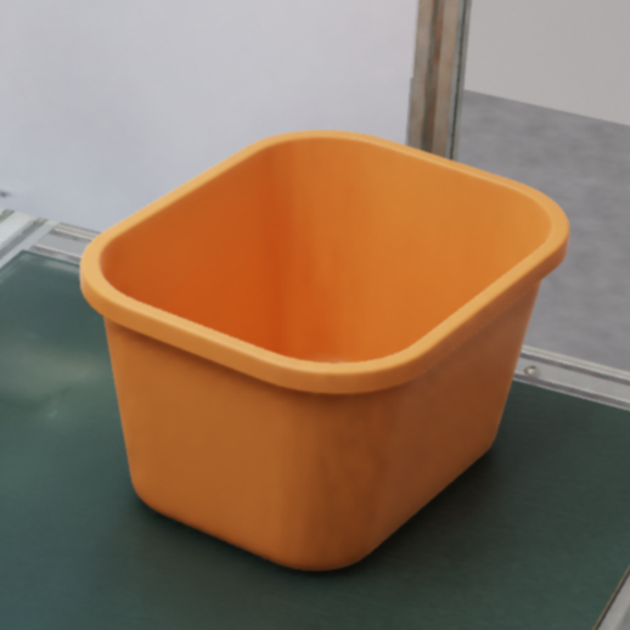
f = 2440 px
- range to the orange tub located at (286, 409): 1.4 m.
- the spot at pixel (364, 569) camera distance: 1.5 m.
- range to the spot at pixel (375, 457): 1.5 m.
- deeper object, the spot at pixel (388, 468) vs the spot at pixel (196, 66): The spot at pixel (196, 66).
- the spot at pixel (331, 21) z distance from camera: 1.7 m.
